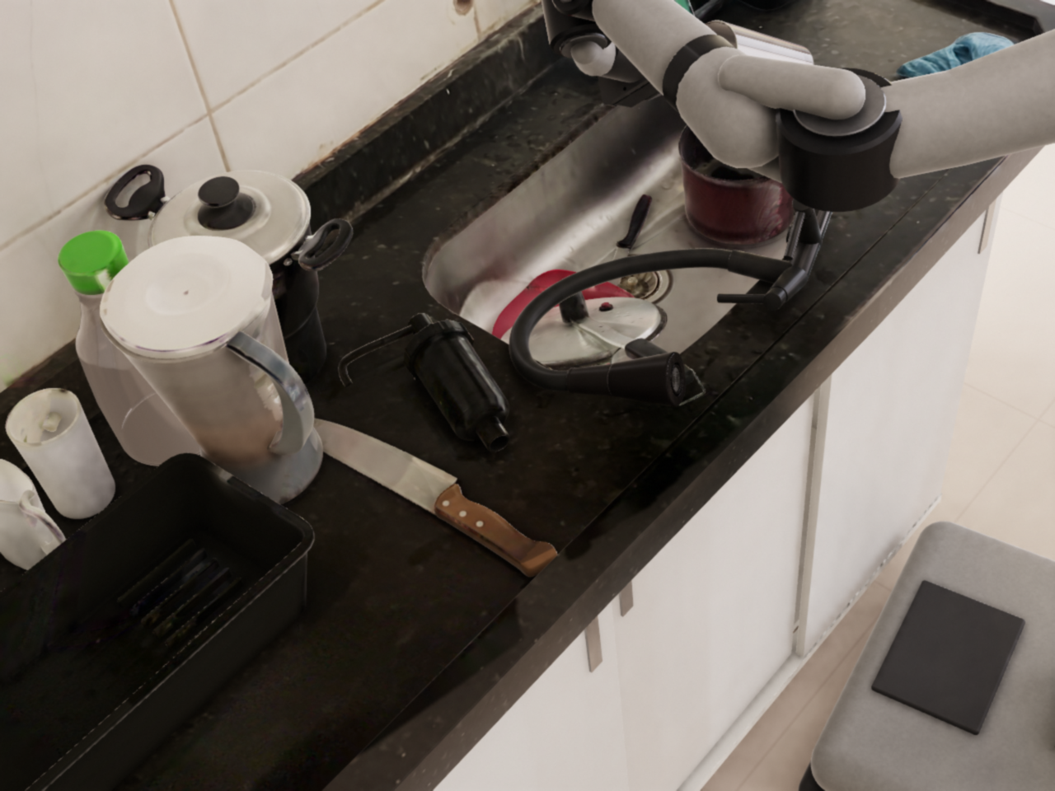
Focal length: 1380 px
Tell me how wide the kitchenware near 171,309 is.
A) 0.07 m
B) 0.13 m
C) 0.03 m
B
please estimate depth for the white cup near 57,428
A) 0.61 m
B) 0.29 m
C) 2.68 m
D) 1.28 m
D
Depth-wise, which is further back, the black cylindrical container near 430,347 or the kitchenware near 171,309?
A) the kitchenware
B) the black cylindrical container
B
